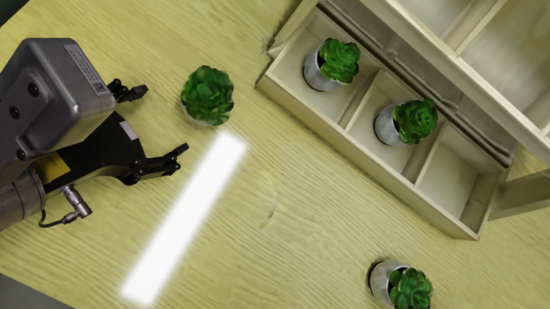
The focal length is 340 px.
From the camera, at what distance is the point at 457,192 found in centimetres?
56.0

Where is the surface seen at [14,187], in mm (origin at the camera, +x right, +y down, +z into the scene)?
(-178, 22, 233)

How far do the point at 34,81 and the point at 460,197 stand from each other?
0.589 meters

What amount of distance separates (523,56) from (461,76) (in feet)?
0.299

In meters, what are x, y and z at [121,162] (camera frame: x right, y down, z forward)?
(-0.140, 0.007, 0.311)

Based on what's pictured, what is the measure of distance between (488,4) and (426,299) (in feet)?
1.147

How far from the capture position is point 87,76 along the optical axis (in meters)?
0.160

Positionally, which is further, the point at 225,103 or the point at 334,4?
the point at 334,4

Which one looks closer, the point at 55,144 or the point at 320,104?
the point at 55,144

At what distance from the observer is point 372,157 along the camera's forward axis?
0.467 meters

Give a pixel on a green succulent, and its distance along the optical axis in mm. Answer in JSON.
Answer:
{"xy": [213, 109], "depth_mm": 392}

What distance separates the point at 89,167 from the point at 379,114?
408 mm

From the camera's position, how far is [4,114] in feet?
0.527

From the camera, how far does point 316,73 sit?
18.18 inches

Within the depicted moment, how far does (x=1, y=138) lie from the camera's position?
0.167 m

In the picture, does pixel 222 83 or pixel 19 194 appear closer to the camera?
pixel 19 194

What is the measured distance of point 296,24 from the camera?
426mm

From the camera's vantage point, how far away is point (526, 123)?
353 mm
